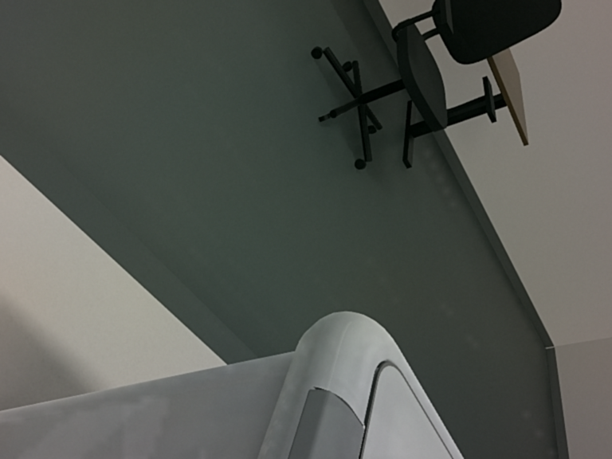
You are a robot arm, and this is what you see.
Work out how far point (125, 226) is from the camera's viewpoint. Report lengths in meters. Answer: roughly 1.68 meters
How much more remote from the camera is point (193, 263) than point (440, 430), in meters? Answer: roughly 1.60 meters
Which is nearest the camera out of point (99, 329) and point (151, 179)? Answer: point (99, 329)
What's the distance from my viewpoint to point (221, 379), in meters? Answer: roughly 0.27 meters
